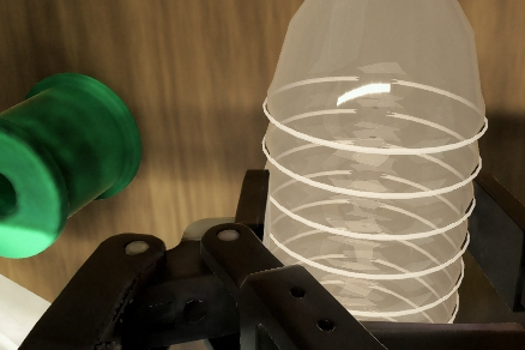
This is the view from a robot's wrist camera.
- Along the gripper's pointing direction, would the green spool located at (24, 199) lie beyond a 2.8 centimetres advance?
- No
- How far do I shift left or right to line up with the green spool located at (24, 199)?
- Seen from the wrist camera, the green spool located at (24, 199) is offset from the fingertips by 10.9 centimetres to the left.
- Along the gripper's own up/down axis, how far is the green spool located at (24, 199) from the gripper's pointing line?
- Seen from the wrist camera, the green spool located at (24, 199) sits off the gripper axis vertically, at 0.8 centimetres down.
